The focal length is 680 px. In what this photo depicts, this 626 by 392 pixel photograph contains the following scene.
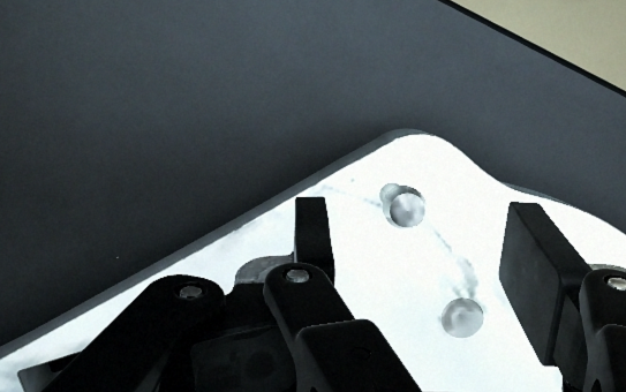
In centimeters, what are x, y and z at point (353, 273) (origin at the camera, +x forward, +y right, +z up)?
(21.0, 1.2, -2.4)

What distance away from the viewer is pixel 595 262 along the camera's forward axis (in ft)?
0.699

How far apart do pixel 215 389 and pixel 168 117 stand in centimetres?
12.4

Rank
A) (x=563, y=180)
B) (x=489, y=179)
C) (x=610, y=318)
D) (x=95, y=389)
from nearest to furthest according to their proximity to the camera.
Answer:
1. (x=95, y=389)
2. (x=610, y=318)
3. (x=489, y=179)
4. (x=563, y=180)

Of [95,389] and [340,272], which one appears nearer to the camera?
[95,389]

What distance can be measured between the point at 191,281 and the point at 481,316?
0.123 metres

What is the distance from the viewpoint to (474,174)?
207 millimetres

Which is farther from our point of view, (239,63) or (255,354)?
(239,63)

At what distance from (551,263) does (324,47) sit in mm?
112

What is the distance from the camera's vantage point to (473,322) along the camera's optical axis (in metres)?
0.216

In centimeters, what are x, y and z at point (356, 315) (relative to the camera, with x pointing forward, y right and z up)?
(21.2, 1.3, -3.7)

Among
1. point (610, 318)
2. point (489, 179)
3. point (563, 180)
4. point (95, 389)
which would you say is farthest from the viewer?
point (563, 180)

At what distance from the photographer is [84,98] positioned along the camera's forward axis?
8.65 inches

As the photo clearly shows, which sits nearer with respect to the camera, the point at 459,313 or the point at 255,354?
the point at 255,354

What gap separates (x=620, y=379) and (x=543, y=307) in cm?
5.0

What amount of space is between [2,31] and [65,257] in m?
0.076

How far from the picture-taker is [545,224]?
15.3cm

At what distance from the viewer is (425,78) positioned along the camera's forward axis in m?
0.224

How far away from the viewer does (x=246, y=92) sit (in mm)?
222

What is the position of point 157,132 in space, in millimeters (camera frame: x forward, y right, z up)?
(223, -51, 21)

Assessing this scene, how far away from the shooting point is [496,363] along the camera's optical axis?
0.217 metres

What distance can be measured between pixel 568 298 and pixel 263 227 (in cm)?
9.8

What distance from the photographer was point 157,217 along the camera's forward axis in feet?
0.745
